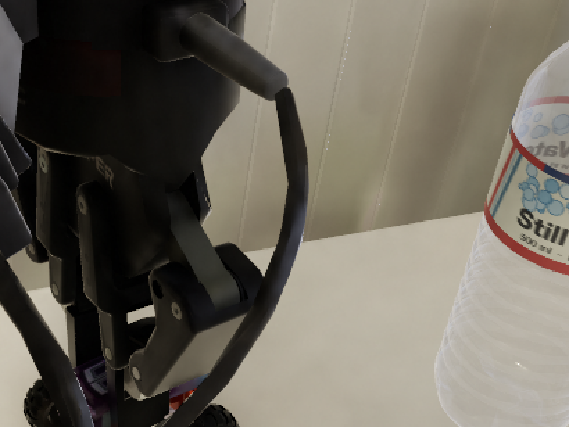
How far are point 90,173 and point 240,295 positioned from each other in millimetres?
60

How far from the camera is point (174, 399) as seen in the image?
1.283 feet

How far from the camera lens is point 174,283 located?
0.932 feet

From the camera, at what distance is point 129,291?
0.323m

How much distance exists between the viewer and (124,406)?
1.167 feet

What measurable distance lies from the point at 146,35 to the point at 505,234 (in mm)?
186

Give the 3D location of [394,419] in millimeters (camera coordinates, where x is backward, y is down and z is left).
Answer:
(-449, 88, -47)

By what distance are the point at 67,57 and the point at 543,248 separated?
19.8 cm

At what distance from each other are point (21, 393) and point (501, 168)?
8.39 inches

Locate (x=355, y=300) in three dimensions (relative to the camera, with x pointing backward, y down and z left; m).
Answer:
(-0.512, 0.042, -0.035)

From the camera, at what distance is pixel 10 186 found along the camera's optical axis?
192 mm

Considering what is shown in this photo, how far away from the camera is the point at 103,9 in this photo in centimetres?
25.2

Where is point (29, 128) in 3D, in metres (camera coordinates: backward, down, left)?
(-0.277, -0.023, 0.067)

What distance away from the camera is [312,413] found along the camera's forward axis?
0.445 m

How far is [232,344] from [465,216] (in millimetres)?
393

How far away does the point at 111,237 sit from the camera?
311 mm

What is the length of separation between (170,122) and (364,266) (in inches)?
10.74

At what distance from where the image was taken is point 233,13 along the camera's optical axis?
277mm
